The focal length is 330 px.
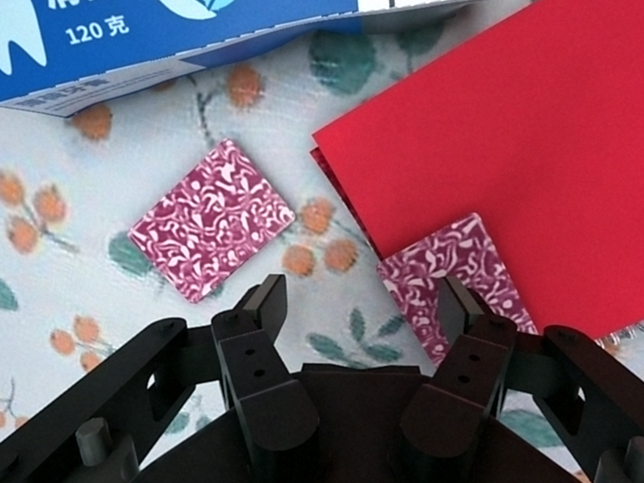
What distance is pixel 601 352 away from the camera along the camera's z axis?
0.08m

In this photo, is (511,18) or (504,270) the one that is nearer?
(511,18)

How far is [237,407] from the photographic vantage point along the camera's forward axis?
69 millimetres

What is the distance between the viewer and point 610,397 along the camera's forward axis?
0.07 metres

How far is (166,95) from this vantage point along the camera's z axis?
188 millimetres

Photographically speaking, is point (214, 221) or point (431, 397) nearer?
point (431, 397)

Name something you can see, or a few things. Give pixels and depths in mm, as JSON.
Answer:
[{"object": "playing card", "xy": [222, 228], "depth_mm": 195}]

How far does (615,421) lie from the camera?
0.220ft

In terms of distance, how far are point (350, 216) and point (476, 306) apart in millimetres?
90

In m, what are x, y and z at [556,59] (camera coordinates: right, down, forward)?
(0.101, -0.079, 0.133)

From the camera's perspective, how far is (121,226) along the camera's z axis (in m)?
0.21

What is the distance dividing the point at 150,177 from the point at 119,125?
1.27 inches

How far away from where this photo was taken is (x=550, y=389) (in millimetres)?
93

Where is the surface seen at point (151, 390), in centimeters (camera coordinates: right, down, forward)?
(-5.3, 4.7, 10.9)

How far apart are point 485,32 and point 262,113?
0.11 meters

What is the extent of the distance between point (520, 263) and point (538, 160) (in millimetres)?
52

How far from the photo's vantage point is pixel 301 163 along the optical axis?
0.18 meters

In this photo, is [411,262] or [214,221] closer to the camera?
[411,262]
